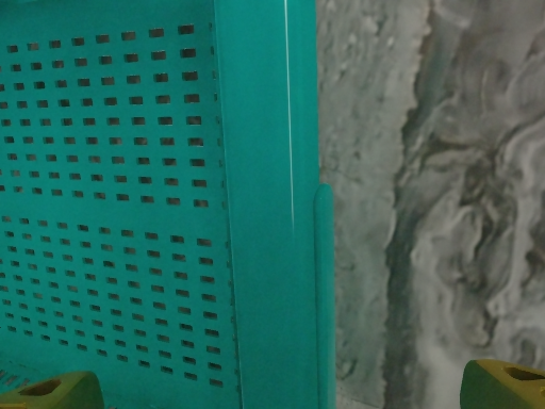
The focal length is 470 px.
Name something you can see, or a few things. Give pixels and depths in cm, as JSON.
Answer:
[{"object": "teal basket", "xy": [280, 339], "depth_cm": 8.0}]

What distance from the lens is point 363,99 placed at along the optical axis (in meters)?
0.169

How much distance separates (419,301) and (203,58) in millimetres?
128

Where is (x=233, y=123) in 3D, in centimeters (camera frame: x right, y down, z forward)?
(-0.6, -1.3, 7.3)

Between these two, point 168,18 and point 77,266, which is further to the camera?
point 77,266

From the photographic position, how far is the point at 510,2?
0.143 metres

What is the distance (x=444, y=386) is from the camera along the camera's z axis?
183mm

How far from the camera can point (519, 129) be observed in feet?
0.494

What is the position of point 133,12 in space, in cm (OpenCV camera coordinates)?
(-5.8, -8.1, 19.7)

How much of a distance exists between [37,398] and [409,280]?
0.136m

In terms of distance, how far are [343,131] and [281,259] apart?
109mm

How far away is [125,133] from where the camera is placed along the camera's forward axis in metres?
0.215

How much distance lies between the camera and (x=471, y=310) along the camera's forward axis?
0.171 m

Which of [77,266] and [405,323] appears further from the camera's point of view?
[77,266]

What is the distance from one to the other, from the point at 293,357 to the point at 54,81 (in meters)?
0.200

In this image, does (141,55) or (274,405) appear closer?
(274,405)

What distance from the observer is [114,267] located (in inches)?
9.46

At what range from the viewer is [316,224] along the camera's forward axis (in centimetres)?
7.6
